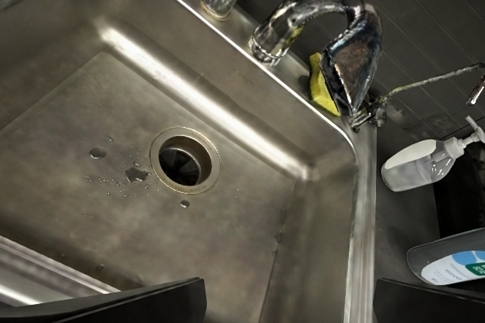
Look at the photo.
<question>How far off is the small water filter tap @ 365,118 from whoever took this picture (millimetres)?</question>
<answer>Roughly 557 millimetres.</answer>
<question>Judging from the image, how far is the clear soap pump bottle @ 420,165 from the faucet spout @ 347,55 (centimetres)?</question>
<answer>33.4 centimetres</answer>
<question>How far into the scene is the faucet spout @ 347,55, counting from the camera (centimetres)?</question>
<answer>The depth is 23.2 centimetres.</answer>
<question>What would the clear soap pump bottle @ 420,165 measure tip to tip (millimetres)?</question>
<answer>It comes to about 112 millimetres.</answer>
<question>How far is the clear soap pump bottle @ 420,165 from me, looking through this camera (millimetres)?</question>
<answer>Looks like 499 millimetres.</answer>
